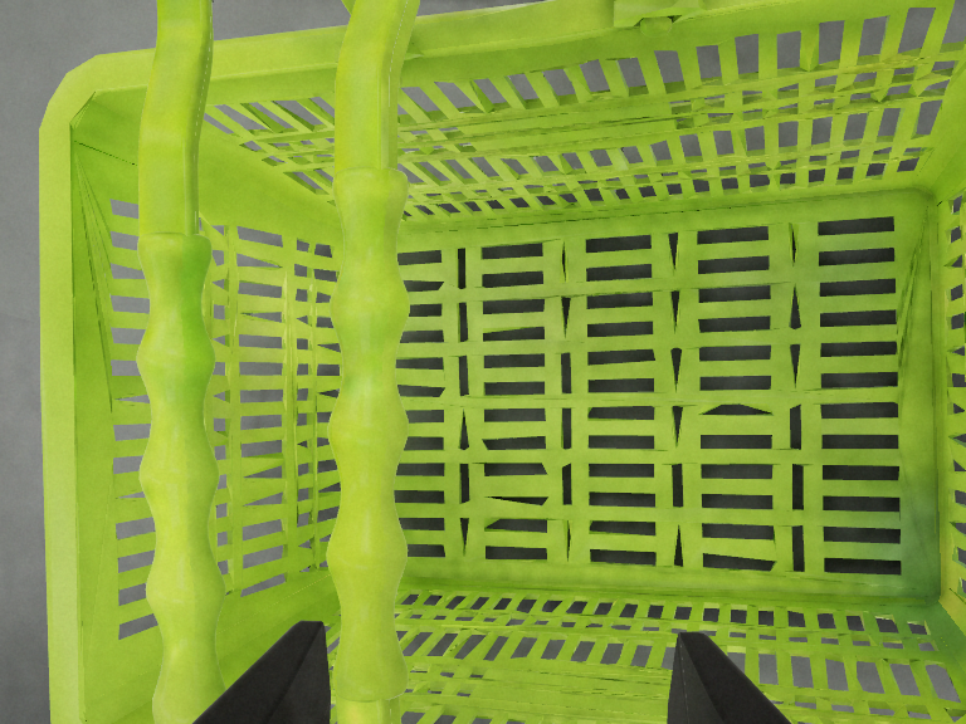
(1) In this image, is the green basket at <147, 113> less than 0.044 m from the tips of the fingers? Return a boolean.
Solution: false
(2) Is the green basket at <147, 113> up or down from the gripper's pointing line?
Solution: up
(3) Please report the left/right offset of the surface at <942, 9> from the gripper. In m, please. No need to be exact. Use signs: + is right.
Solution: 0.12
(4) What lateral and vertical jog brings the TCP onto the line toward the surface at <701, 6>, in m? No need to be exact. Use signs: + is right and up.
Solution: [0.05, 0.05]
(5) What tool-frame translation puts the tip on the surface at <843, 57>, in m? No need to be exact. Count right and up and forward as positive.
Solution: [0.10, 0.03, 0.23]
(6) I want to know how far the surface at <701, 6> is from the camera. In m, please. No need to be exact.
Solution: 0.26
